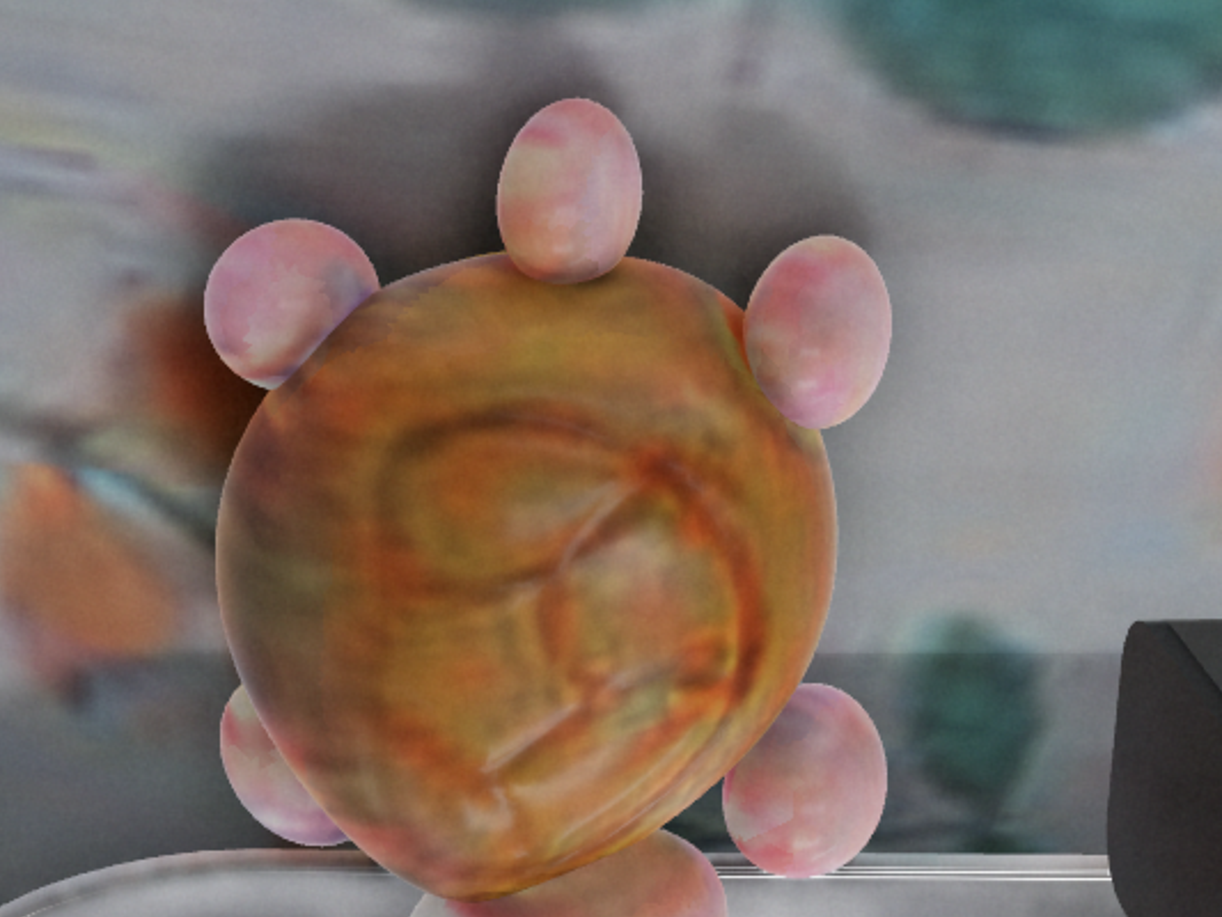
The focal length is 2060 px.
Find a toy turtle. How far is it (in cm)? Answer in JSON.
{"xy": [528, 588], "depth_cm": 15.0}
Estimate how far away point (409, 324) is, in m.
0.15
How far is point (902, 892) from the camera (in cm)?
19.1
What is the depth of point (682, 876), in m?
0.17
